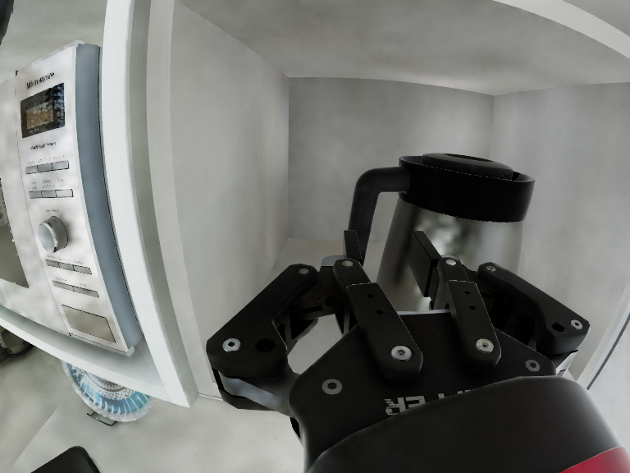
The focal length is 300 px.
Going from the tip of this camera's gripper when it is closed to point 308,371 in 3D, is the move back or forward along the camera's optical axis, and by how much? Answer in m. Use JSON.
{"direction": "back", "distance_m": 0.094}

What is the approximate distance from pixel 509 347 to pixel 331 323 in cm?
24.8

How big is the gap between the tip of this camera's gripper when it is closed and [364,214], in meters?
0.074

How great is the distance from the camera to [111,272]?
0.205 m

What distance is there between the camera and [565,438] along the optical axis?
2.6 centimetres

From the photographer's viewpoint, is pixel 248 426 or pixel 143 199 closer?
pixel 143 199

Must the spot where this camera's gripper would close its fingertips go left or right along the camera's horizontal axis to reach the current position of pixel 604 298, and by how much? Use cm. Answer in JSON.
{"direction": "right", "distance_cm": 22.6}

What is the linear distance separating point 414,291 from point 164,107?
0.230m

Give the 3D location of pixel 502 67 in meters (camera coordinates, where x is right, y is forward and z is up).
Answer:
(0.195, 0.236, 0.175)

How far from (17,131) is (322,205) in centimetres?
45.3

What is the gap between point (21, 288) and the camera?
0.217 meters

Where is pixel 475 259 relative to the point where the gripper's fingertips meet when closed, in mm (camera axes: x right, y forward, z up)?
(86, 41, -12)

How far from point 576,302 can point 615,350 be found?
0.077 metres

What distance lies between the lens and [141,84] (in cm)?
13.7

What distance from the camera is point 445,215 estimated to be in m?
0.218

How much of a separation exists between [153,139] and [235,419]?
0.779m

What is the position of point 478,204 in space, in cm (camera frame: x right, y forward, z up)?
(12.1, 20.0, 2.3)

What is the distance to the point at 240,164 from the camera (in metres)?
0.277

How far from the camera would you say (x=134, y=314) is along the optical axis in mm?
240

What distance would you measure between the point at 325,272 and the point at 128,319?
205 mm

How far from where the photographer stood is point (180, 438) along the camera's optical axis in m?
0.605

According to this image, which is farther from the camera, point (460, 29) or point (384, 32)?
point (384, 32)

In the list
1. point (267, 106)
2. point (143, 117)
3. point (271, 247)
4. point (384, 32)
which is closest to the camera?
point (143, 117)

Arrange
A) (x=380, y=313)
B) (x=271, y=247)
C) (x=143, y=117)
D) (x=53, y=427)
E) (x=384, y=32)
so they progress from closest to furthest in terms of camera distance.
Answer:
(x=380, y=313) → (x=143, y=117) → (x=384, y=32) → (x=271, y=247) → (x=53, y=427)

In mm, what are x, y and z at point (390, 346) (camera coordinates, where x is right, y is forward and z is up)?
(20, 75, -29)

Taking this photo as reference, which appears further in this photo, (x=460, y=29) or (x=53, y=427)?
(x=53, y=427)

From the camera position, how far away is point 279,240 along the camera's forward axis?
0.473 meters
